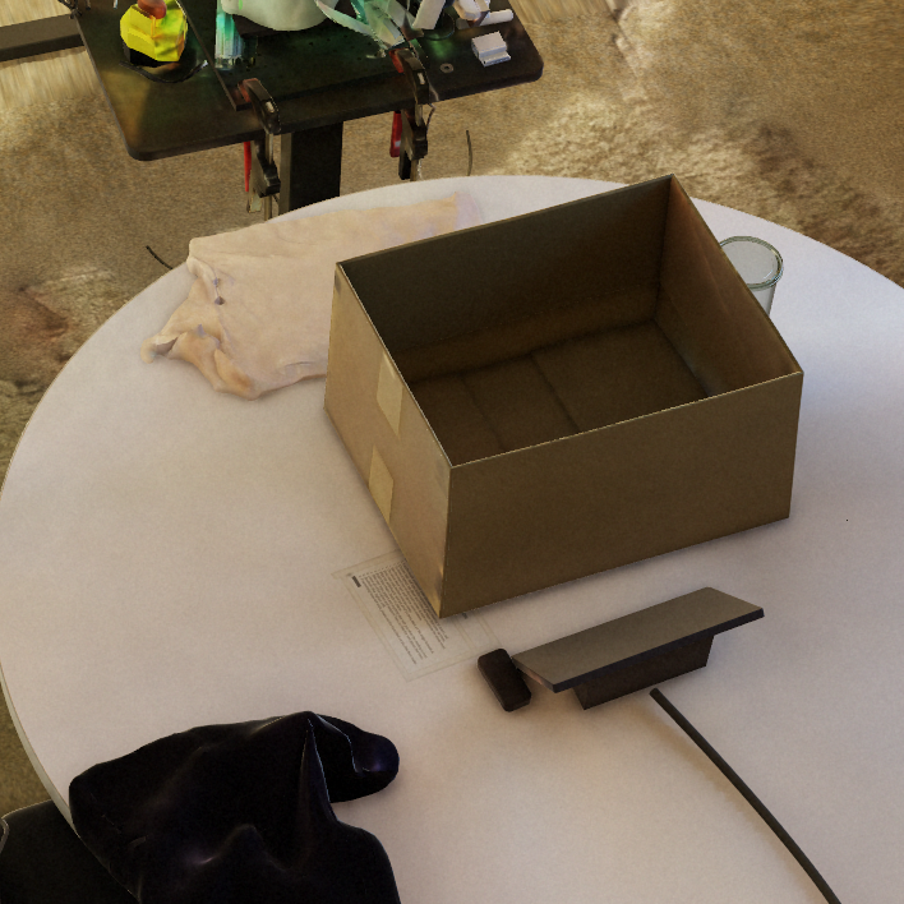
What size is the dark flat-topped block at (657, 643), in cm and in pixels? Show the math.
Real size: about 28.3 cm
Edge pixels: (542, 684), (760, 607)
Apparent size = sqrt((760 - 542)^2 + (684 - 607)^2) = 231 px
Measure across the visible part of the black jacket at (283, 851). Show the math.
Real size: about 31.5 cm
Edge pixels: (103, 866), (381, 844)
Apparent size = sqrt((381 - 103)^2 + (866 - 844)^2) = 279 px
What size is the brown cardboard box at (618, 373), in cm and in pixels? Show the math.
Real size: about 54.7 cm
Edge pixels: (347, 452), (776, 328)
Apparent size = sqrt((776 - 347)^2 + (452 - 328)^2) = 447 px
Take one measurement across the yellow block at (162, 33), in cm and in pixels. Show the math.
Real size: about 9.3 cm
Edge pixels: (121, 33), (187, 33)
Apparent size = 187 - 121 = 66 px
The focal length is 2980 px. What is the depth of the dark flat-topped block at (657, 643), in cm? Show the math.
Depth = focal length * real size / apparent size = 2980 * 28.3 / 231 = 365.1 cm
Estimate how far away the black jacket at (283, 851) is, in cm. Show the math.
Depth = focal length * real size / apparent size = 2980 * 31.5 / 279 = 336.5 cm
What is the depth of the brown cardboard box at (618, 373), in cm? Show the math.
Depth = focal length * real size / apparent size = 2980 * 54.7 / 447 = 364.7 cm
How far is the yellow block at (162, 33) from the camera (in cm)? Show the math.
Depth = focal length * real size / apparent size = 2980 * 9.3 / 66 = 419.9 cm
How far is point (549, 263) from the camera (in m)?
3.758
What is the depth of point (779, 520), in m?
3.710
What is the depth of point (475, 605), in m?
3.594
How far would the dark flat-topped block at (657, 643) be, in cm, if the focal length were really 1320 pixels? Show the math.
Depth = focal length * real size / apparent size = 1320 * 28.3 / 231 = 161.7 cm
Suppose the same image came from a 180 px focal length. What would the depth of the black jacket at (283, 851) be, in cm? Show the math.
Depth = focal length * real size / apparent size = 180 * 31.5 / 279 = 20.3 cm
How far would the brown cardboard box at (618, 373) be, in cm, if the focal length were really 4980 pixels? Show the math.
Depth = focal length * real size / apparent size = 4980 * 54.7 / 447 = 609.4 cm
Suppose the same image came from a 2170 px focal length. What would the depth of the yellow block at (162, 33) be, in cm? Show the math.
Depth = focal length * real size / apparent size = 2170 * 9.3 / 66 = 305.8 cm
